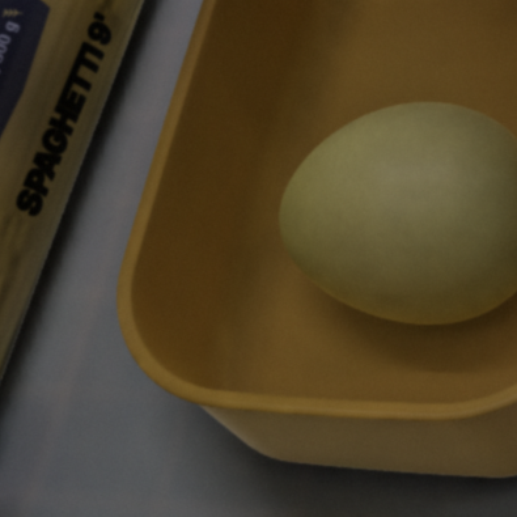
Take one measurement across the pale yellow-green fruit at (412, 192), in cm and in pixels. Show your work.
Actual size ≈ 6.9 cm
Endpoints: (412, 103), (412, 322)
Size in the image = 322 − 103 = 219 px
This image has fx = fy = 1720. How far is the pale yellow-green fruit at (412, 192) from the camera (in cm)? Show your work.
Distance from the camera = focal length × actual size / size in the image = 1720 × 6.9 / 219 = 54.2 cm
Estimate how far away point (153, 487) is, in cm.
58.2
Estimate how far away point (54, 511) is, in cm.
59.1
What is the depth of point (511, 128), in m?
0.608
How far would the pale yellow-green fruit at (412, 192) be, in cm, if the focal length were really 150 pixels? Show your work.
Distance from the camera = focal length × actual size / size in the image = 150 × 6.9 / 219 = 4.7 cm
